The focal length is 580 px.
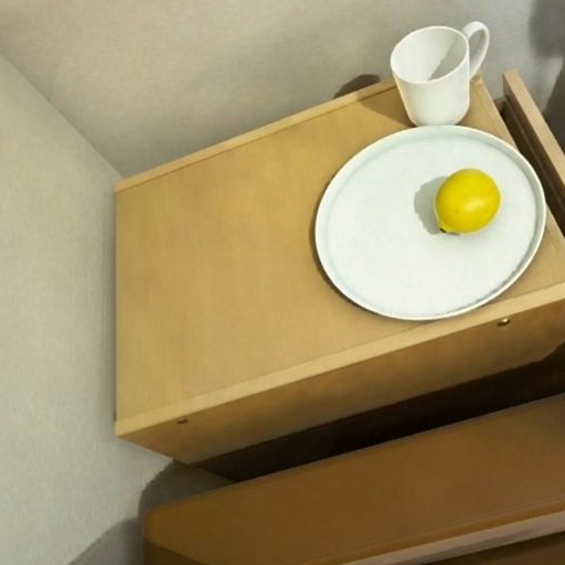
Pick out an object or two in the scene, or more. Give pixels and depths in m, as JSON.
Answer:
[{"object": "white mug", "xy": [443, 59], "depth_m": 0.717}, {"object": "lemon", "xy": [476, 202], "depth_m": 0.603}]

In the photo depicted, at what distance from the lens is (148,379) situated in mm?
723

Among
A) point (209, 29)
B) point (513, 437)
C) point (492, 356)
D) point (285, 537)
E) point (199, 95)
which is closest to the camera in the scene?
point (513, 437)

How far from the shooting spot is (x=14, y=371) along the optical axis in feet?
2.12

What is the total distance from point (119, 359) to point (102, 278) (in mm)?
167

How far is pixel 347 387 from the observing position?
69.5 centimetres

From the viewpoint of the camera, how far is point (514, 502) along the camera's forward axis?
555 millimetres

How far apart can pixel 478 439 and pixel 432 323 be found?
126mm

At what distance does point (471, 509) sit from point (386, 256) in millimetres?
280

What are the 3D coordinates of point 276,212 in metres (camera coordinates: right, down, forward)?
(-0.007, -0.093, 0.770)

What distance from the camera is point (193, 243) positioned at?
79.6 cm

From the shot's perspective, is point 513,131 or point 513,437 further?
point 513,131

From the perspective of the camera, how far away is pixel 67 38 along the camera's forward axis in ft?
2.62

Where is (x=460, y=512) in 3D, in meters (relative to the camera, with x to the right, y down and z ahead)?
(0.175, 0.225, 0.570)

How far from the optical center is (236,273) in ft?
2.45

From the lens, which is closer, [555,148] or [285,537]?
[285,537]

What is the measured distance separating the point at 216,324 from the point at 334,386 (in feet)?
0.53

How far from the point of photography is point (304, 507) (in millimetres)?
629
